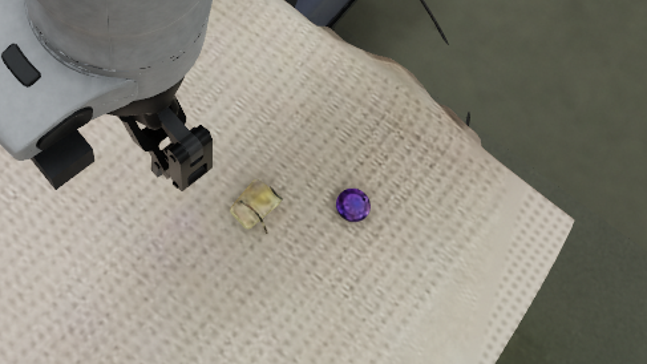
I'm about to grab the purple disc seen at (350,202). How wide is it? Tell me briefly. -> Roughly 28 mm.
how far is the purple disc seen at (350,202) from the pale yellow block seen at (245,205) in real life
Tell me briefly. -> Estimated: 85 mm.
